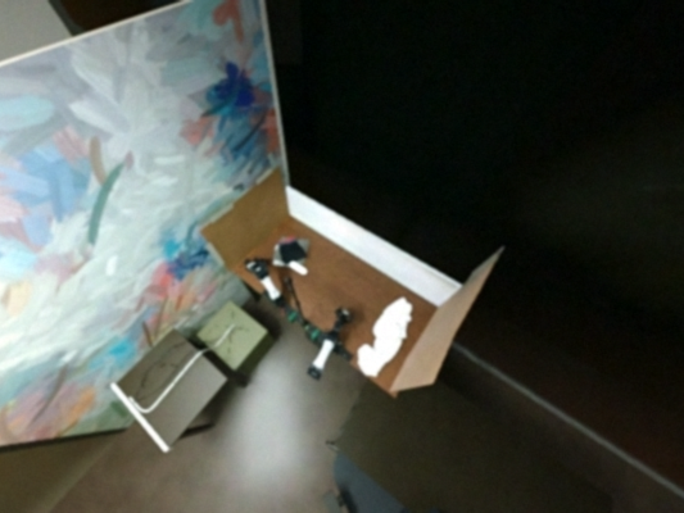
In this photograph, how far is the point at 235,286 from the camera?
2.381 meters

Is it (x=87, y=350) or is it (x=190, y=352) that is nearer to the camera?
(x=87, y=350)

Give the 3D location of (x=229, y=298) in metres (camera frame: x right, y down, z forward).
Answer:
(-1.147, 0.420, 2.391)

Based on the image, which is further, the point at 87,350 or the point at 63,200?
the point at 87,350

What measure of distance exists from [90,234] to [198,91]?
84.8 centimetres

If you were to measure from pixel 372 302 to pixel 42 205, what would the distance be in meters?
1.959

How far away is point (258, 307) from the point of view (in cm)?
272.1

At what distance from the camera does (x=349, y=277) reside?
218.8 centimetres

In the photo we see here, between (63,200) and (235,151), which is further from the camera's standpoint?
(235,151)

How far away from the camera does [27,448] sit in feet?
4.332

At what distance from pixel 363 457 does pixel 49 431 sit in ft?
6.501

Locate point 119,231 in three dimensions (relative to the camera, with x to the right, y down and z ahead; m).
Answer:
(-1.131, -0.127, 1.157)

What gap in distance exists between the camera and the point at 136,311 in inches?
58.91

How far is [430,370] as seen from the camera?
1.202 metres

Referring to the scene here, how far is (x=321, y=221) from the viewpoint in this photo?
2239 mm

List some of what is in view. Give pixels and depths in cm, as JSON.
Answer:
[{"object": "olive-green box", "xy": [250, 341], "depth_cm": 206.3}, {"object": "dark folded clothing", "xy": [289, 246], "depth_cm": 217.3}, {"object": "white crumpled clothing", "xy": [374, 359], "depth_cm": 183.2}]

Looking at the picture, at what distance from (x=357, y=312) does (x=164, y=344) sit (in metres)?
1.507

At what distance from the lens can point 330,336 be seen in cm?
170.5
